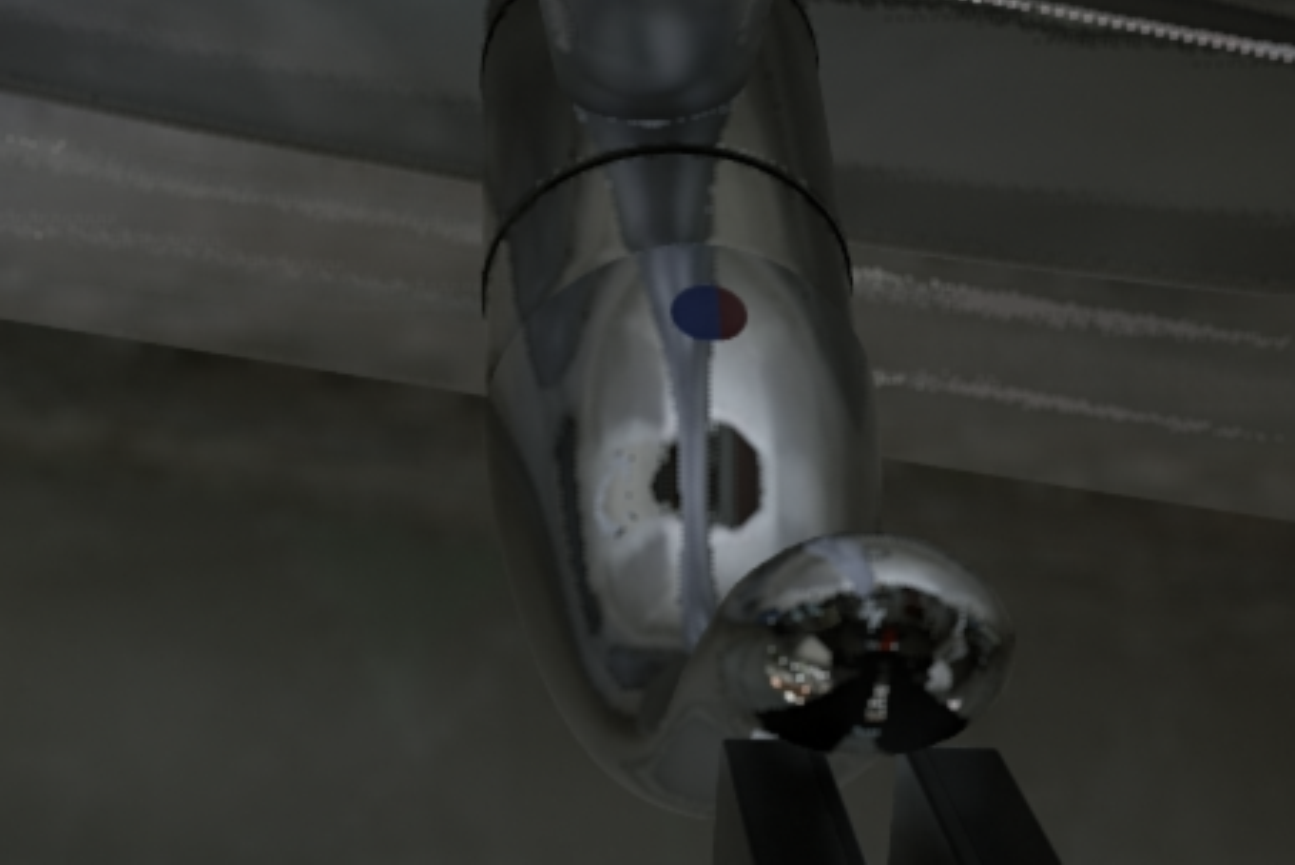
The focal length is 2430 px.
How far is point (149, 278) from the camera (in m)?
0.369
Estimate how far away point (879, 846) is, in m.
0.377
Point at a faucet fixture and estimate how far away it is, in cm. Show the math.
Location: (663, 492)
Edges: (525, 638), (881, 443)
Apparent size = √((881 - 525)² + (638 - 443)²) = 406 px
Actual size ≈ 4.4 cm
Depth = focal length · actual size / apparent size = 2430 · 4.4 / 406 = 26.3 cm
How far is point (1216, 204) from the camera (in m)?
0.349
